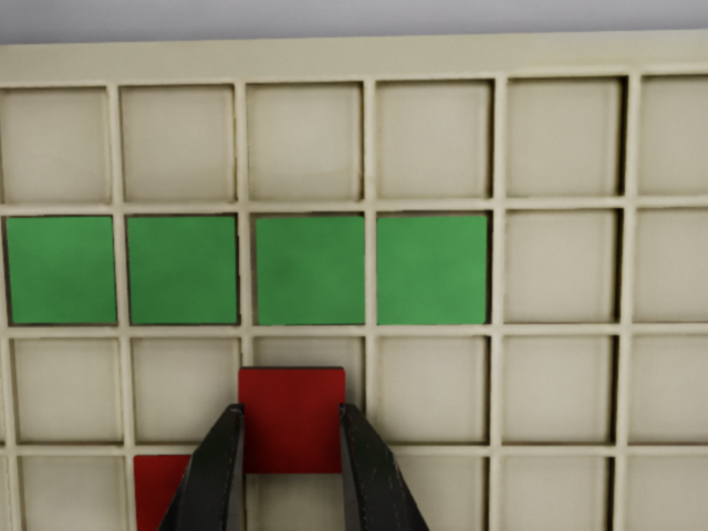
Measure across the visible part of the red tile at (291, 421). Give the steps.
Real size: about 2.5 cm
Endpoints: (291, 366), (291, 473)
Size in the image = 473 - 366 = 107 px
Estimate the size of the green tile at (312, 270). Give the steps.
Real size: about 2.5 cm
Endpoints: (257, 271), (364, 270)
Size in the image = sqrt((364 - 257)^2 + (271 - 270)^2) = 107 px
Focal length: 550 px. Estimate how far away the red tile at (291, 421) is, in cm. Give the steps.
Distance = focal length * real size / size in the image = 550 * 2.5 / 107 = 12.9 cm
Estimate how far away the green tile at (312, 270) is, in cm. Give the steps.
Distance = focal length * real size / size in the image = 550 * 2.5 / 107 = 12.9 cm
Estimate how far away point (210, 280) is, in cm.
12.6
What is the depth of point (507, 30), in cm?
12.6
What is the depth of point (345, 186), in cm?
12.6
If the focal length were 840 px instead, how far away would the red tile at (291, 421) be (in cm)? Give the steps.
Distance = focal length * real size / size in the image = 840 * 2.5 / 107 = 19.6 cm
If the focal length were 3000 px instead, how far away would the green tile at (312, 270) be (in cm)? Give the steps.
Distance = focal length * real size / size in the image = 3000 * 2.5 / 107 = 70.1 cm
